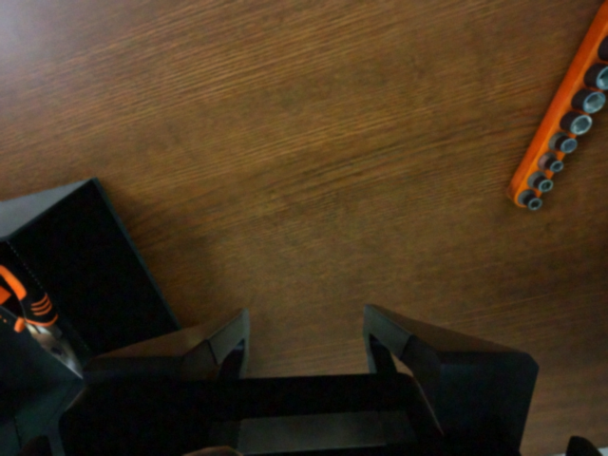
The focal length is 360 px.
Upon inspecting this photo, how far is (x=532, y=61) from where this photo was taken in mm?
208

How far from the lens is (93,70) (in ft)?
0.696

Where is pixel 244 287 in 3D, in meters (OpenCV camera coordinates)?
(-0.048, 0.048, 0.292)

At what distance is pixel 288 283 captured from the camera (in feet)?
0.949

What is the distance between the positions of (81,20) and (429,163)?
0.224 metres

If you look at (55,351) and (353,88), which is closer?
(353,88)

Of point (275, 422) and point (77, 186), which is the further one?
point (77, 186)

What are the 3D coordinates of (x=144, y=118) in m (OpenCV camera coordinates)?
(-0.100, -0.069, 0.226)

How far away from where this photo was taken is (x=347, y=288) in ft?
0.956

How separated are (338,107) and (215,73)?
0.077 metres

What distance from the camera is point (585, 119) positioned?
203mm

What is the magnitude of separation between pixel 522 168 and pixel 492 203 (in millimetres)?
31

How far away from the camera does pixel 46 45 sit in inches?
8.09

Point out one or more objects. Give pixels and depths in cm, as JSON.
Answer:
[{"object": "steel socket", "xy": [548, 158], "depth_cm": 22.0}]

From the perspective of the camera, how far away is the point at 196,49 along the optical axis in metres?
0.206

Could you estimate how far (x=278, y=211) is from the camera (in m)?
0.257

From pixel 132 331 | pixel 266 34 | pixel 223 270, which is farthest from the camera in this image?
pixel 223 270

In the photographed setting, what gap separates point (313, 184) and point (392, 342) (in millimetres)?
153
